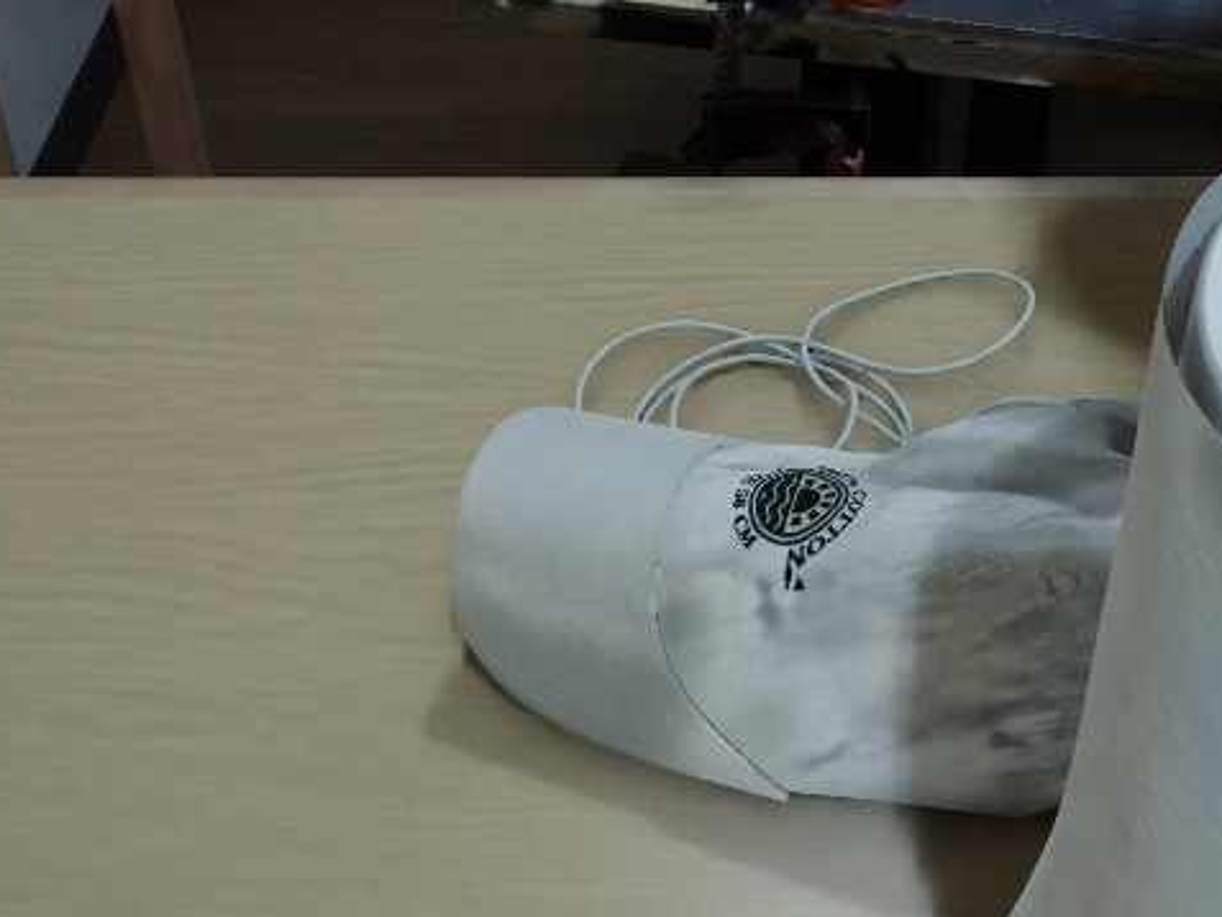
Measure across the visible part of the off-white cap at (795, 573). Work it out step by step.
Real size ~ 11.8 cm
Edges: (795, 446), (795, 790)
Size in pixels = 790 - 446 = 344 px
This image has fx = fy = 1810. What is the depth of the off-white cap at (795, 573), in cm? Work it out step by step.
Distance from the camera = focal length * real size / size in pixels = 1810 * 11.8 / 344 = 62.1 cm
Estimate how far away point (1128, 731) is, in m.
0.351
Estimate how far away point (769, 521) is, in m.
0.571
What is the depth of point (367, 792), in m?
0.607
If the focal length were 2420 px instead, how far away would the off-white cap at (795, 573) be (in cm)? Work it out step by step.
Distance from the camera = focal length * real size / size in pixels = 2420 * 11.8 / 344 = 83.0 cm
